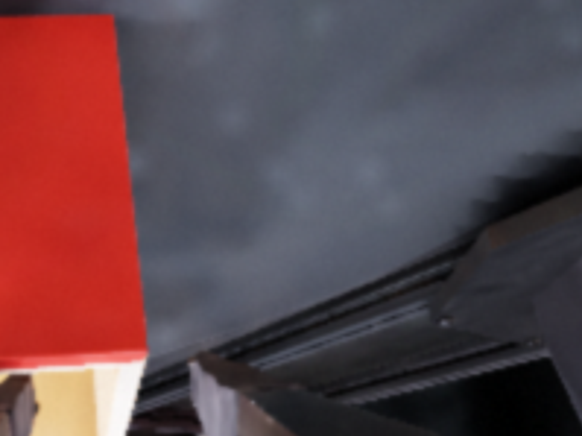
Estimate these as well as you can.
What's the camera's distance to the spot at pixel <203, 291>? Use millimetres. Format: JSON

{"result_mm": 339}

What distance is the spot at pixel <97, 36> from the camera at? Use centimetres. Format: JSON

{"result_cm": 16.0}

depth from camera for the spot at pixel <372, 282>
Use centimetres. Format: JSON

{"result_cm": 36.7}

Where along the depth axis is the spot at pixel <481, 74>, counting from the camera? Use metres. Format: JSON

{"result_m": 0.223}

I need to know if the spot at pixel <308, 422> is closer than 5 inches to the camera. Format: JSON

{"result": true}

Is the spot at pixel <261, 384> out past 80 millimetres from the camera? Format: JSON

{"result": true}

